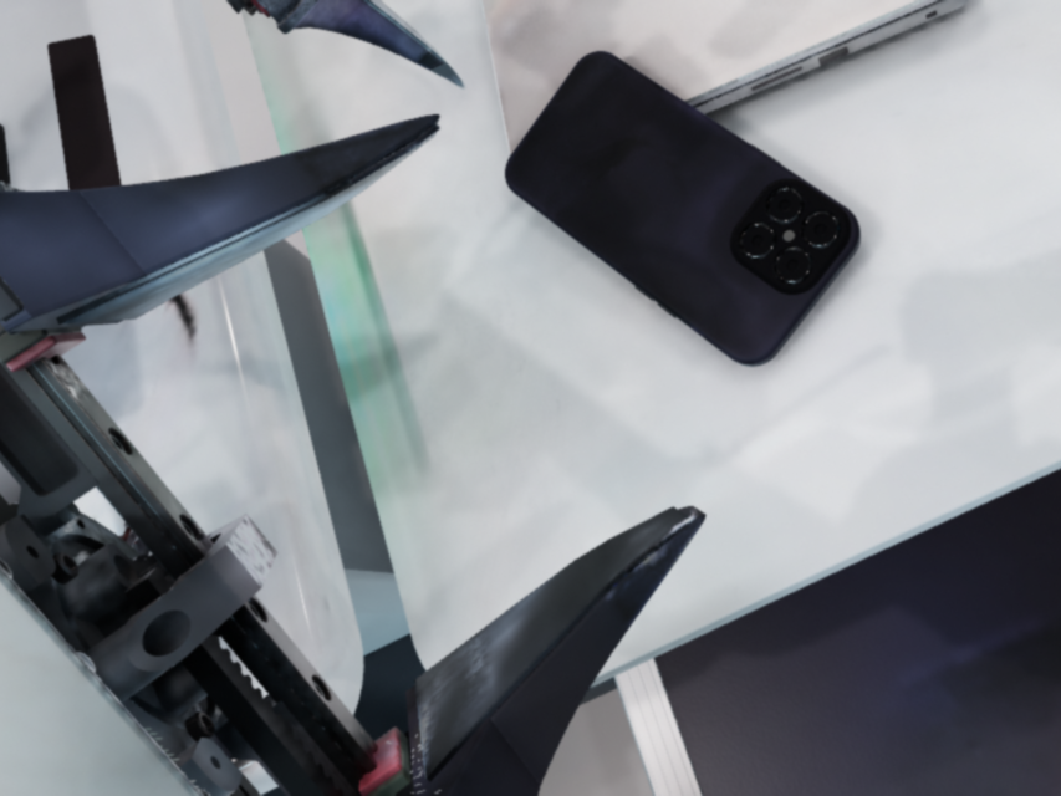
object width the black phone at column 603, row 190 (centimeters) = 8.0
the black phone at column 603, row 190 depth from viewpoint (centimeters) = 44.4
